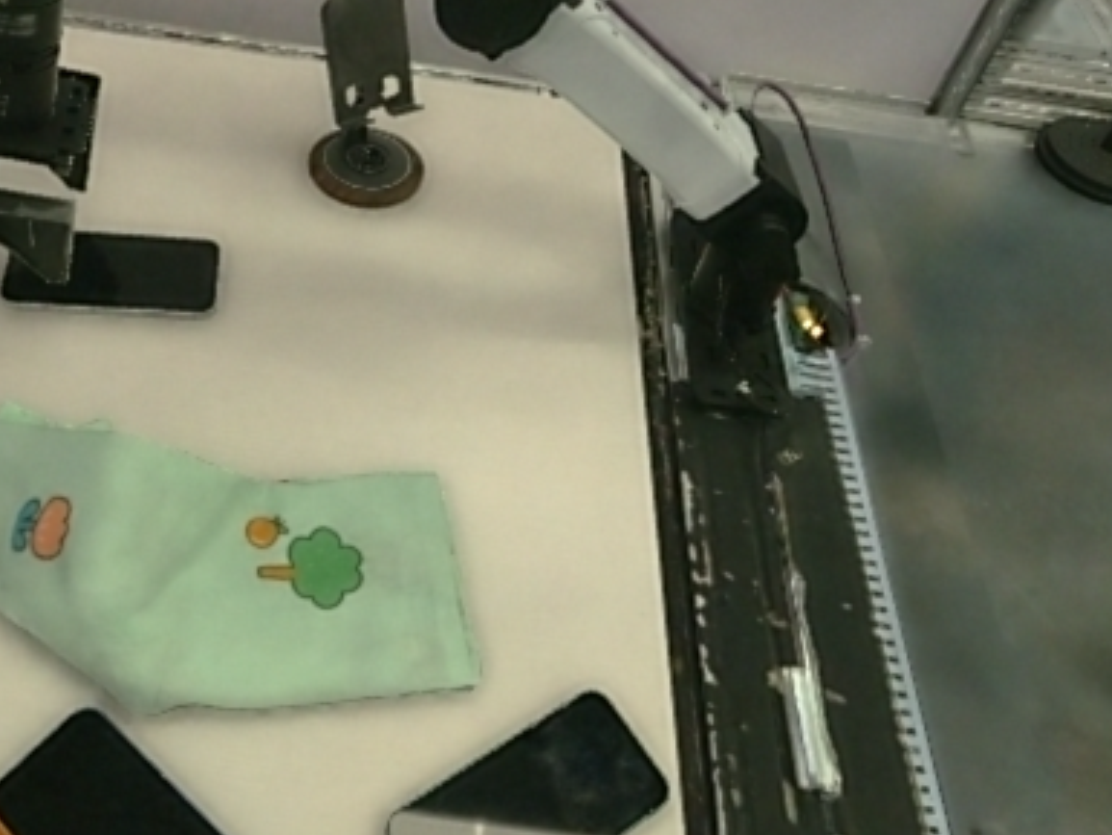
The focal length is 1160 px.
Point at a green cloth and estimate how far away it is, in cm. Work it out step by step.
Position in the image: (96, 564)
Edges: (157, 716), (200, 459)
Apparent span = √((200 − 157)² + (716 − 459)²) = 261 px
True span ≈ 14.0 cm
Distance = focal length × true span / apparent span = 1160 × 14.0 / 261 = 62.2 cm
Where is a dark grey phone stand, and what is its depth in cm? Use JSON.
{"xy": [350, 171], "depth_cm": 91.8}
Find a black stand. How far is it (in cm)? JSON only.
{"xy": [1070, 151], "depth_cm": 105.2}
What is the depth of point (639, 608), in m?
0.70
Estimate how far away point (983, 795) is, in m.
0.65
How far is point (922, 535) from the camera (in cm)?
76.3
